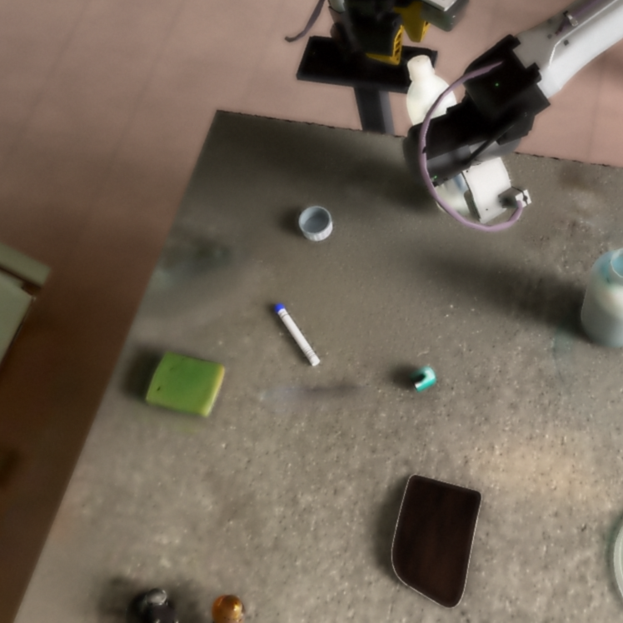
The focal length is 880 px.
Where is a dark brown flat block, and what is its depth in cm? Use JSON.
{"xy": [438, 571], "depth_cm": 98.6}
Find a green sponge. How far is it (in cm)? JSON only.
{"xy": [196, 381], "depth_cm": 113.6}
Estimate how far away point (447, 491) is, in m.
1.035
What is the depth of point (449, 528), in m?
1.003
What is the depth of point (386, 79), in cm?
134.2
